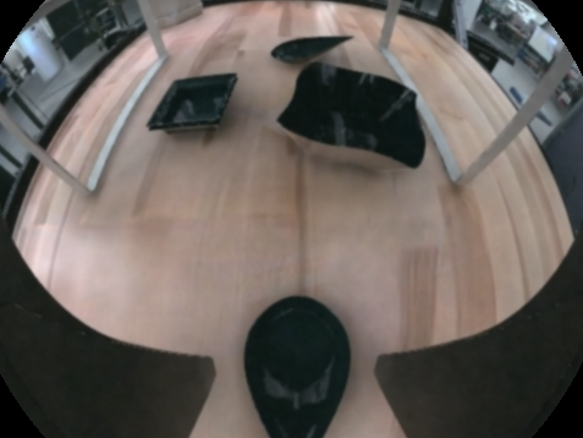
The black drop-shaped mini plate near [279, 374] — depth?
It's 9.6 cm away.
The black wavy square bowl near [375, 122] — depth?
It's 16.2 cm away.
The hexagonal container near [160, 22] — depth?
It's 27.3 cm away.
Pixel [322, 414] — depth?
It's 7.8 cm away.
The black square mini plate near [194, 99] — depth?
It's 16.4 cm away.
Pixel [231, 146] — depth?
It's 15.2 cm away.
